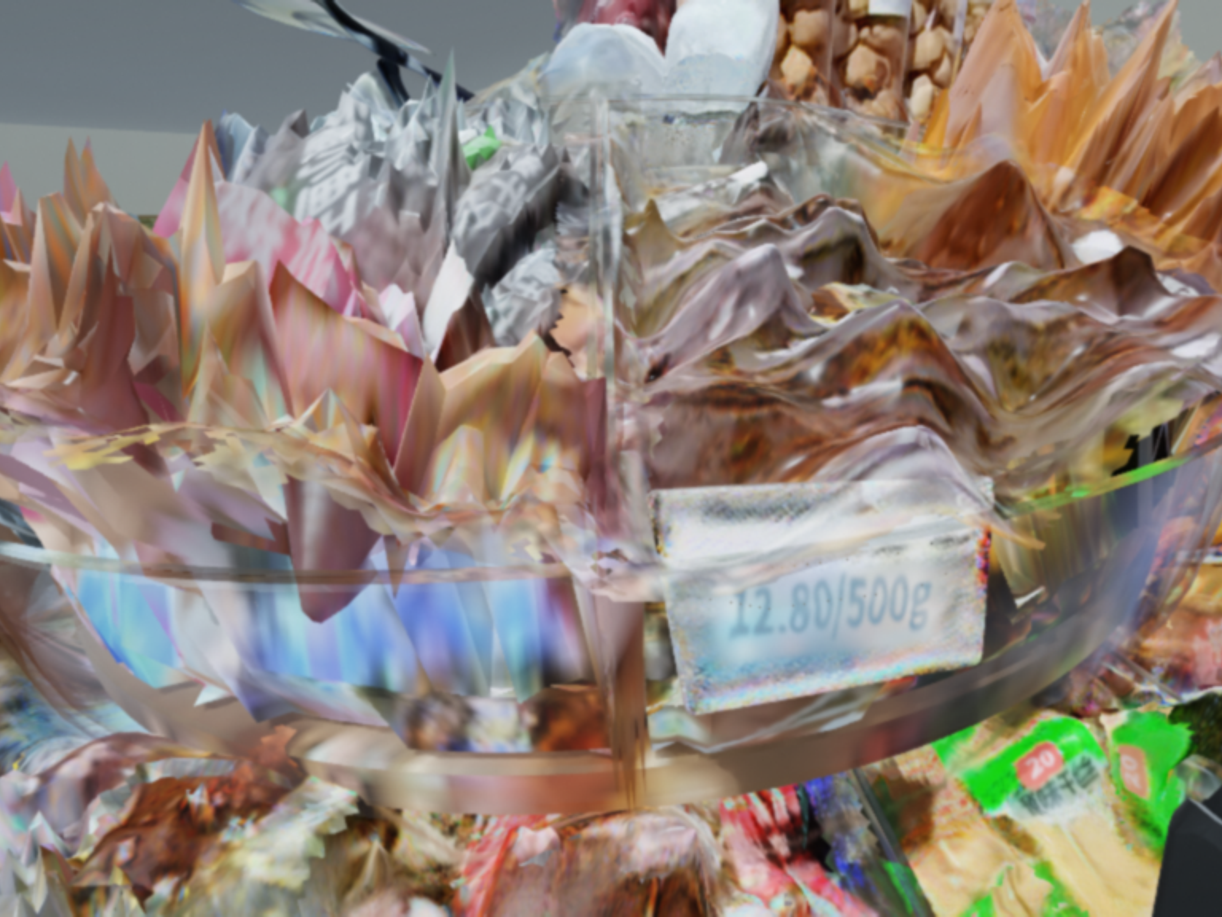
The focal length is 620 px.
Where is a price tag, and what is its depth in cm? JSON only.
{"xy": [754, 639], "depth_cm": 14.1}
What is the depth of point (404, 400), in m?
0.156
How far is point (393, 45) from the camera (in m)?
0.351
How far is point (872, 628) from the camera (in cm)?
14.7
